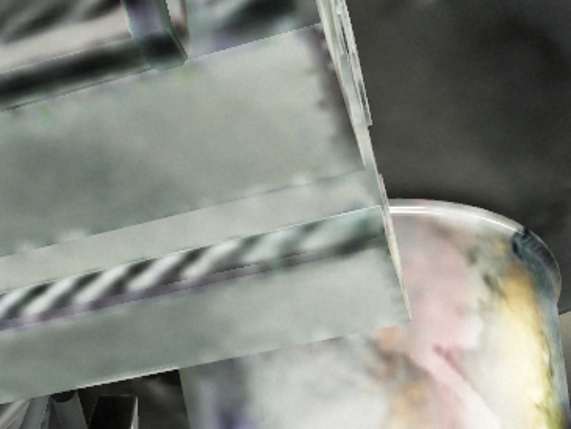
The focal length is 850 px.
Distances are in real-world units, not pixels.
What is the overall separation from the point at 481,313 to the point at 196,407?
53mm

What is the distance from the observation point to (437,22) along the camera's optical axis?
0.377 ft

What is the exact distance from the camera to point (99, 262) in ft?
0.250

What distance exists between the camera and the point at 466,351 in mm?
137

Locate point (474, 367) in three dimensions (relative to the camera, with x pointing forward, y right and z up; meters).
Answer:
(0.136, 0.029, -0.024)

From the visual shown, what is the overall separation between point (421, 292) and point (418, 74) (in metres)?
0.037

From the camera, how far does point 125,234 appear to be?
7.5 centimetres

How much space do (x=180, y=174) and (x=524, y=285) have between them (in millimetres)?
108

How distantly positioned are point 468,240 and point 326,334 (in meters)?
0.077

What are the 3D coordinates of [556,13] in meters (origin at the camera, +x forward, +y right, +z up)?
(0.116, 0.036, 0.027)

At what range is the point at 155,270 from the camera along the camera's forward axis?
2.69 inches

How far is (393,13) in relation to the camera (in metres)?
0.113

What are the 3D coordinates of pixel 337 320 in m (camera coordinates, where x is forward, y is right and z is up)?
(0.073, 0.004, -0.009)

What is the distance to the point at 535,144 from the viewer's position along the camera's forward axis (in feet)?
0.455

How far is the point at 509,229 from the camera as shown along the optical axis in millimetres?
153

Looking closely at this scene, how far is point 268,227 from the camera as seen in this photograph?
7.4 cm

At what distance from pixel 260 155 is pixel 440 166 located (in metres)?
0.091

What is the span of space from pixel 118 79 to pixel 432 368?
0.097m
